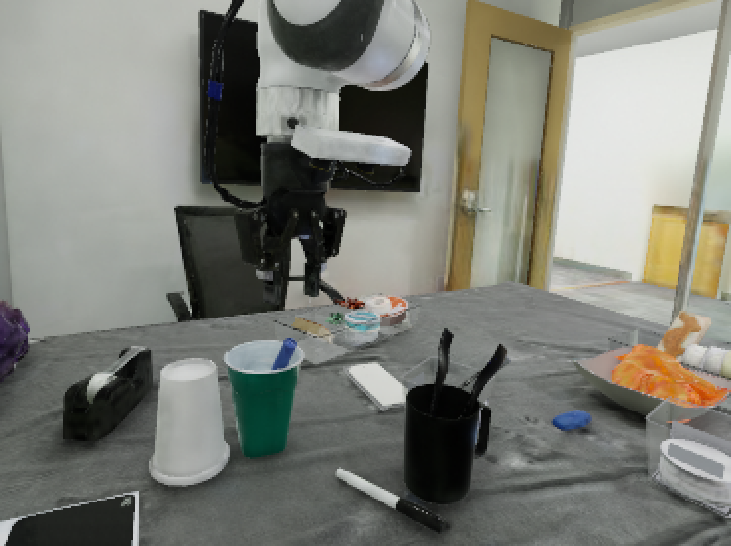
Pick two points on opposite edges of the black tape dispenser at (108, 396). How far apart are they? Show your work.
True size: about 14.5 cm
Endpoints: (63, 428), (152, 367)
Size in pixels = sqrt((152 - 63)^2 + (428 - 367)^2) = 108 px
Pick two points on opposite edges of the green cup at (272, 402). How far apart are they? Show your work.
True size: about 14.2 cm
Endpoints: (261, 340), (281, 452)
Size in pixels = sqrt((281 - 261)^2 + (452 - 340)^2) = 114 px
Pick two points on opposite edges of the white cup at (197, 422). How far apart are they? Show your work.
True size: about 7.4 cm
Endpoints: (156, 418), (223, 426)
Size in pixels = sqrt((223 - 156)^2 + (426 - 418)^2) = 67 px
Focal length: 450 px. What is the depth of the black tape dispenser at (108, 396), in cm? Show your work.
Depth = focal length * true size / size in pixels = 450 * 14.5 / 108 = 60.4 cm
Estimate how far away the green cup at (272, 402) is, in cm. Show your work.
Depth = focal length * true size / size in pixels = 450 * 14.2 / 114 = 56.1 cm
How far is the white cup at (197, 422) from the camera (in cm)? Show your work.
Depth = focal length * true size / size in pixels = 450 * 7.4 / 67 = 49.7 cm
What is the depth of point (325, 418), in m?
0.646
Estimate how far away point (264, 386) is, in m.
0.519
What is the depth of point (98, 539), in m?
0.400
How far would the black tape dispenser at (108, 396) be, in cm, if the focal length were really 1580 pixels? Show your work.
Depth = focal length * true size / size in pixels = 1580 * 14.5 / 108 = 212.1 cm
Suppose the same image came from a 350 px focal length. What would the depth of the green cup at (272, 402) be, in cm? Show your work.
Depth = focal length * true size / size in pixels = 350 * 14.2 / 114 = 43.6 cm
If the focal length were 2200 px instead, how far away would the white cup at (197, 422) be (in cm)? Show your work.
Depth = focal length * true size / size in pixels = 2200 * 7.4 / 67 = 243.0 cm
